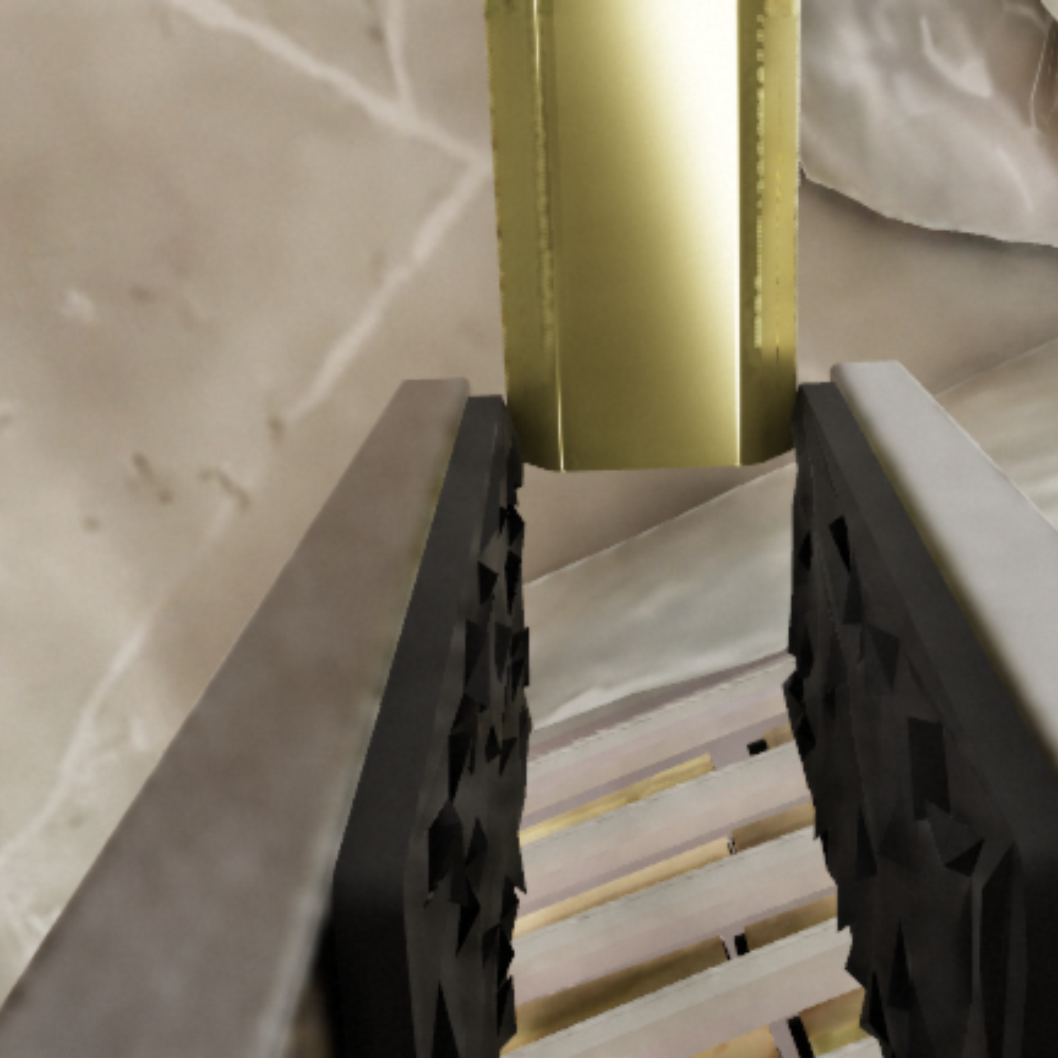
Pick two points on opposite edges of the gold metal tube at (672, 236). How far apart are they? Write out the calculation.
Physical size ~ 1.6 cm
Endpoints: (497, 236), (798, 236)
Size in the image = 798 - 497 = 301 px
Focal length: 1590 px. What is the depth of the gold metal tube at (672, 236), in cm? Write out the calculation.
Depth = focal length * physical size / size in the image = 1590 * 1.6 / 301 = 8.5 cm
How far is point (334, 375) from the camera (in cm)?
26.8
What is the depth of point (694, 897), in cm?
20.5
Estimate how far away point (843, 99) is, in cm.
23.9
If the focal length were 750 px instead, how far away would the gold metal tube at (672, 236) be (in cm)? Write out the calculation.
Depth = focal length * physical size / size in the image = 750 * 1.6 / 301 = 4.0 cm
